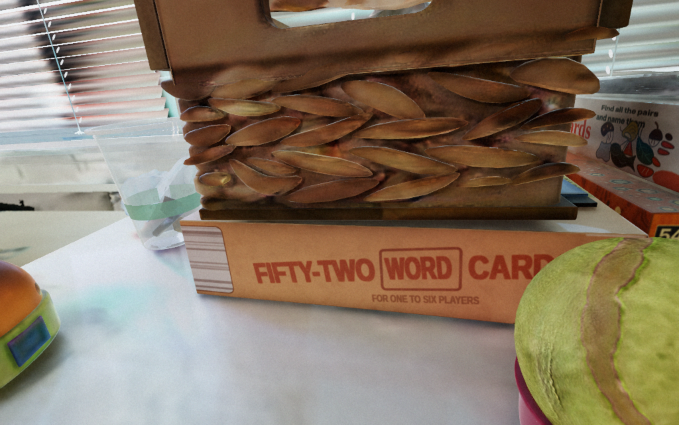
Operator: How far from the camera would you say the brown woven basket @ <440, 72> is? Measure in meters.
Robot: The picture puts the brown woven basket @ <440, 72> at a depth of 0.138 m.
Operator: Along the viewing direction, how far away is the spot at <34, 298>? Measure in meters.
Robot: Judging by eye, the spot at <34, 298> is 0.183 m from the camera.
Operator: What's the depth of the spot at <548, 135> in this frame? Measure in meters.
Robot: The camera is separated from the spot at <548, 135> by 0.136 m.
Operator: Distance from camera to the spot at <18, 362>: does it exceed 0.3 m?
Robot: no
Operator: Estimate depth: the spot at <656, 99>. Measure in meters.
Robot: In camera coordinates, the spot at <656, 99> has a depth of 0.227 m.
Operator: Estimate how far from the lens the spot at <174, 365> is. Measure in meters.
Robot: The distance between the lens and the spot at <174, 365> is 0.174 m.
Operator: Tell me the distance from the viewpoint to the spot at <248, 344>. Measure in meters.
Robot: The camera sees the spot at <248, 344> at a depth of 0.184 m.
